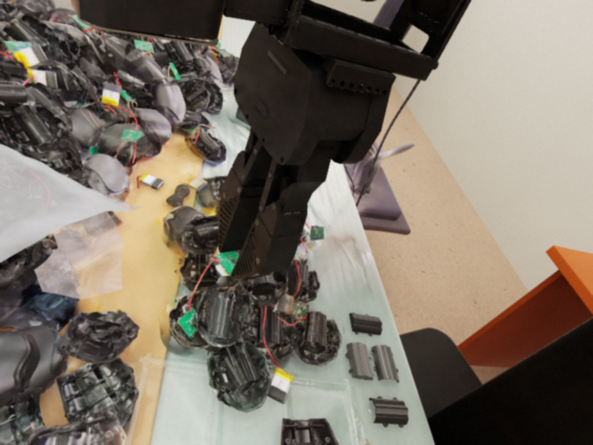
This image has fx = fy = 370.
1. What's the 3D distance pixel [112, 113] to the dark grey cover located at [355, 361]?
approx. 43.5cm
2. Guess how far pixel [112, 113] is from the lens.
approx. 49.3cm
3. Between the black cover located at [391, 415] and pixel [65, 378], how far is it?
approx. 29.4cm
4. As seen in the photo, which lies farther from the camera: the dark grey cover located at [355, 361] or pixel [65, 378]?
the dark grey cover located at [355, 361]
